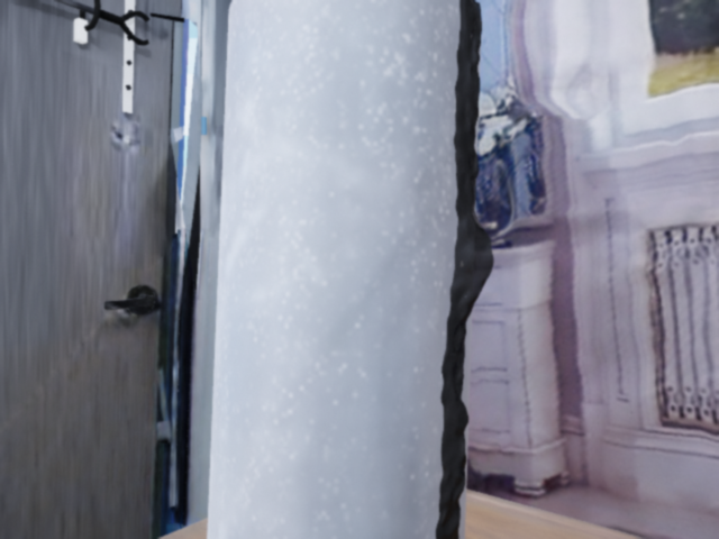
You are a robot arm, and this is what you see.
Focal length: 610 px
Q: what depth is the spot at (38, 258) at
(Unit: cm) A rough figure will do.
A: 159 cm
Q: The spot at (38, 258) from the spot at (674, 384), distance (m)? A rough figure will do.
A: 1.52 m
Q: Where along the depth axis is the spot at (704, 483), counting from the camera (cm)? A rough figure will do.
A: 56 cm
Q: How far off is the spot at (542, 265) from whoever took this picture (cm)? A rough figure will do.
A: 65 cm
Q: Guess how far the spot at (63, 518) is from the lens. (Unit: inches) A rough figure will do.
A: 66 in
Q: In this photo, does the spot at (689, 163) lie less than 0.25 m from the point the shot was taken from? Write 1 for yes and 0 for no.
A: 0
